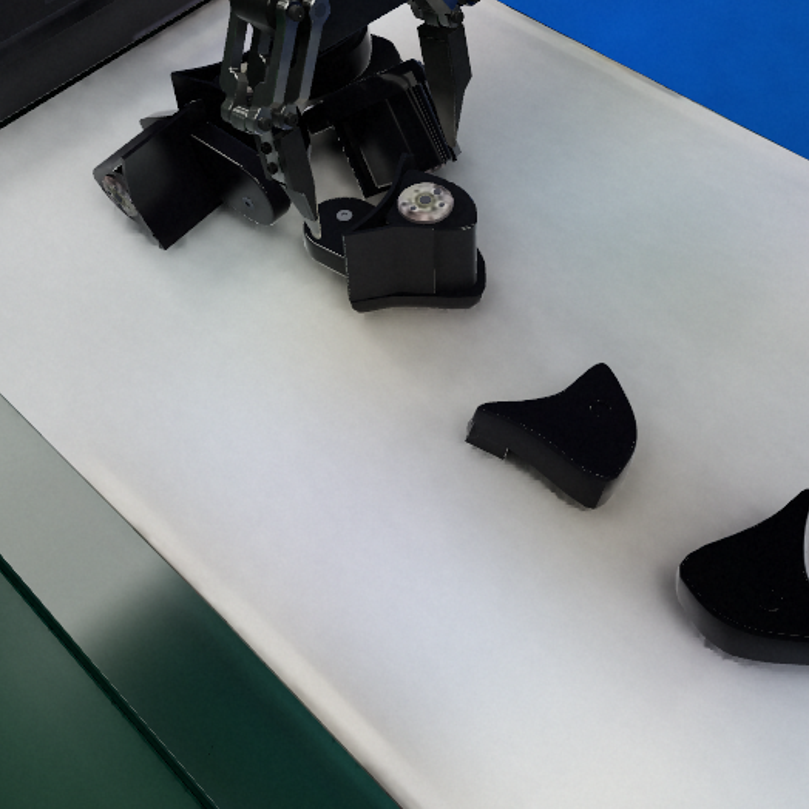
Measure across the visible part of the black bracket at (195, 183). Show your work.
Real size ≈ 6.8 cm
Edges: (149, 232), (238, 140)
Size in the image = √((238 − 149)² + (232 − 140)²) = 128 px
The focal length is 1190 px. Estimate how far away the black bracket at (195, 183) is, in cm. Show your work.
Distance = focal length × real size / size in the image = 1190 × 6.8 / 128 = 63.2 cm
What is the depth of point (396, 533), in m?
0.520
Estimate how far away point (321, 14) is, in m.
0.472
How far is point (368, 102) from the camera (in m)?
0.606
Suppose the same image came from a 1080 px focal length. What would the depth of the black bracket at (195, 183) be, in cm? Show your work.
Distance = focal length × real size / size in the image = 1080 × 6.8 / 128 = 57.4 cm
